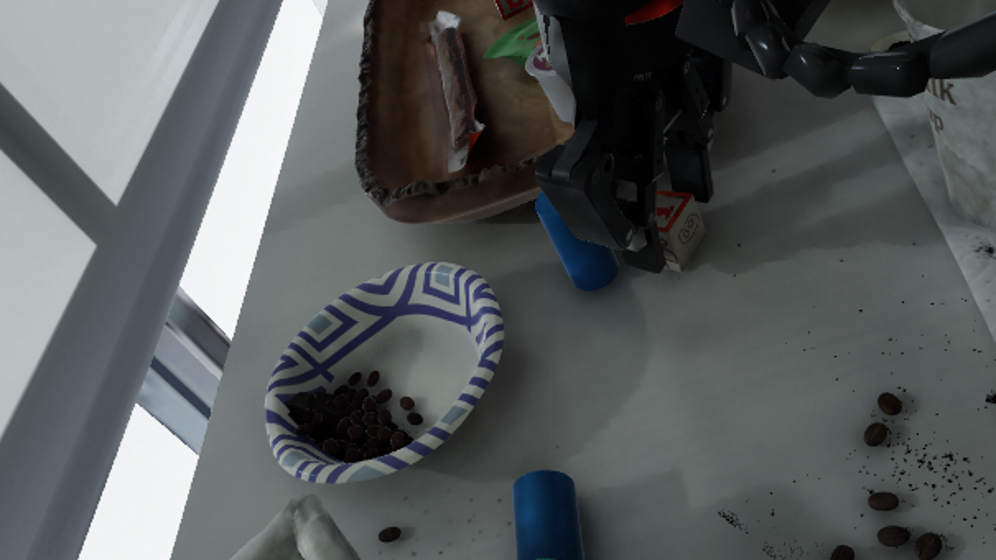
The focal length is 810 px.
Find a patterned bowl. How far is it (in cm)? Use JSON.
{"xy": [442, 318], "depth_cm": 48.8}
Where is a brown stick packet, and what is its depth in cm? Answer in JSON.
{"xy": [463, 140], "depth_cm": 57.0}
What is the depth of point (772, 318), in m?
0.40
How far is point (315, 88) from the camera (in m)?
0.84
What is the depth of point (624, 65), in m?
0.33
